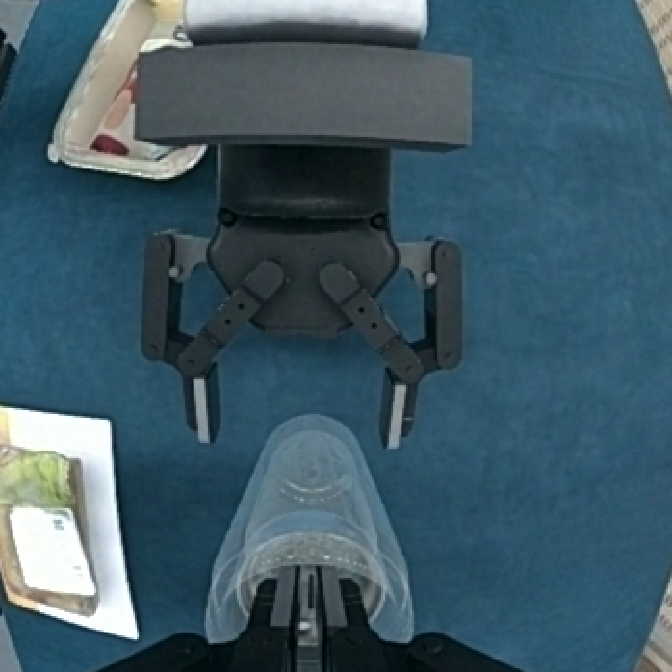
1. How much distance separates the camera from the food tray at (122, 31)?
26.1 centimeters
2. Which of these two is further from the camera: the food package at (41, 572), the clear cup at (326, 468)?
The food package
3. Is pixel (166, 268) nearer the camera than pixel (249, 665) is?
No
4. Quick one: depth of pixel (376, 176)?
15.2 centimeters
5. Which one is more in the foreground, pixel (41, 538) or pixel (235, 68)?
Pixel (235, 68)
